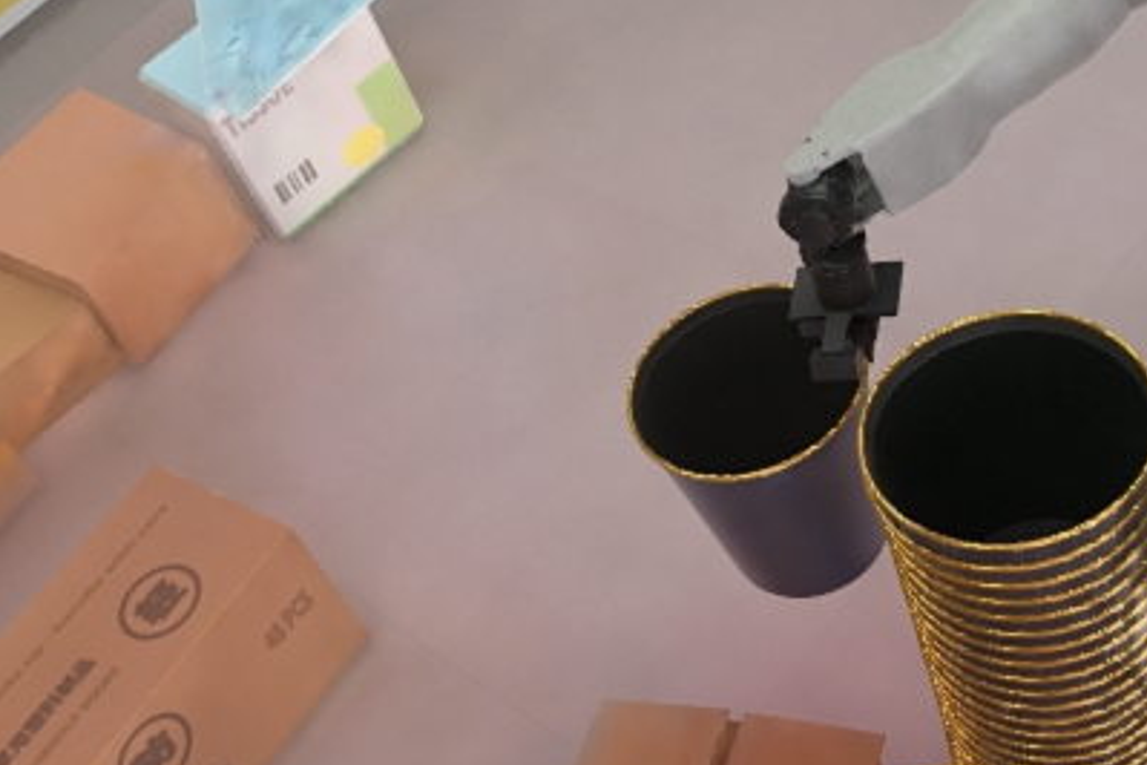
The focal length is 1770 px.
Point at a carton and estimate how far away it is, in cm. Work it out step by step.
Pixel: (110, 220)
Endpoints: (44, 287), (178, 133)
Apparent size = √((178 - 44)² + (287 - 133)²) = 204 px
Physical size ≈ 34.8 cm
Distance from the camera = focal length × physical size / apparent size = 1770 × 34.8 / 204 = 301.9 cm
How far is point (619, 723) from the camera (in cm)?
212.5
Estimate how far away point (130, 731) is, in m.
2.200
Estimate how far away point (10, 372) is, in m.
2.907
